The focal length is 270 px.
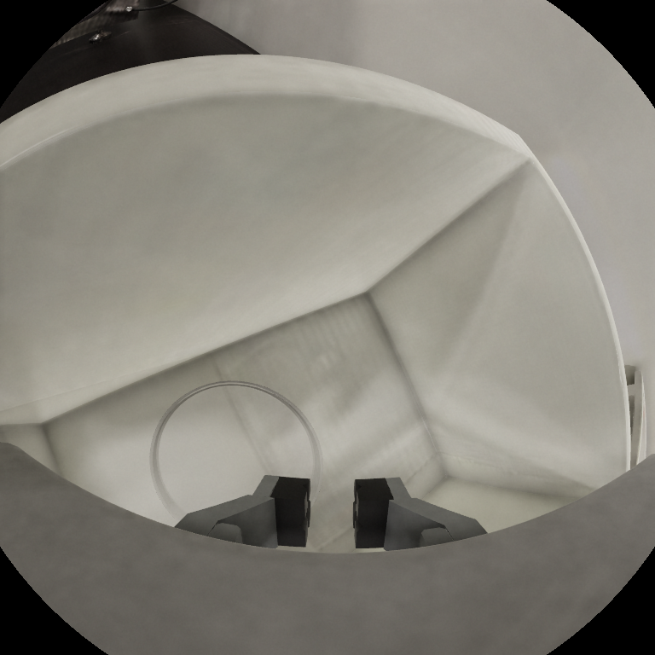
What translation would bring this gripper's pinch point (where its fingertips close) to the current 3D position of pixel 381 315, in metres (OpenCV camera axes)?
(0.029, -0.063, 0.071)

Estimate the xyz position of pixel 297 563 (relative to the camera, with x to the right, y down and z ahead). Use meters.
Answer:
(-0.004, 0.033, 0.028)

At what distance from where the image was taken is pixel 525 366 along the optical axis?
83mm

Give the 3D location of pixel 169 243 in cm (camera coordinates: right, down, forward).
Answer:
(-2.3, -1.2, 3.4)

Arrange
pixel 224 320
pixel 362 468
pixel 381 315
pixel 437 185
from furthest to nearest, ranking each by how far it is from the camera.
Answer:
pixel 381 315 → pixel 362 468 → pixel 224 320 → pixel 437 185

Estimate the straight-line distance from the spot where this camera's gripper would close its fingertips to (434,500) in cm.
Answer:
8.9

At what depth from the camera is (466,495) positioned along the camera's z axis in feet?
0.38

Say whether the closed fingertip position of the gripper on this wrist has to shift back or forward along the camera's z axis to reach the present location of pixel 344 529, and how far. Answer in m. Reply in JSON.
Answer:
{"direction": "forward", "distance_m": 0.035}

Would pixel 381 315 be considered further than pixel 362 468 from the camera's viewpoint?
Yes

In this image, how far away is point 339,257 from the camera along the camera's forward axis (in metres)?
0.08

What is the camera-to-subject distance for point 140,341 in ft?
0.20

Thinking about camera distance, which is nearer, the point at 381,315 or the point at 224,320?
the point at 224,320

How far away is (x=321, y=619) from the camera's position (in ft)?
0.06

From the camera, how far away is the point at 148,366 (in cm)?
8.7

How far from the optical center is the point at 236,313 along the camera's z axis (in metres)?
0.08

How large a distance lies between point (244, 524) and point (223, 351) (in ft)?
0.26

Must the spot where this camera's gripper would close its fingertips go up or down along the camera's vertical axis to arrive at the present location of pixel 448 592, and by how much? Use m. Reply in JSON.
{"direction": "up", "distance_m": 0.024}

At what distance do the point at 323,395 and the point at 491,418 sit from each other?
8.2 centimetres

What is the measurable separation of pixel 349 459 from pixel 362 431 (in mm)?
16

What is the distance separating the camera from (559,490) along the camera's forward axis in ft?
0.24

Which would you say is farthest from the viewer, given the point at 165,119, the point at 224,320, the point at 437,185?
the point at 224,320

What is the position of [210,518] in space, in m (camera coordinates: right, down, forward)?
(-0.026, 0.042, 0.046)

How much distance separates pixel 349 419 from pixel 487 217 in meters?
0.11

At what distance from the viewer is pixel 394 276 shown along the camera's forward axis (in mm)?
130

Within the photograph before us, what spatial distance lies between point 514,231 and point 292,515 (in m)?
0.11

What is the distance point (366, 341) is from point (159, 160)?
0.13m

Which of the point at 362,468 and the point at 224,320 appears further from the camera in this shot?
the point at 362,468
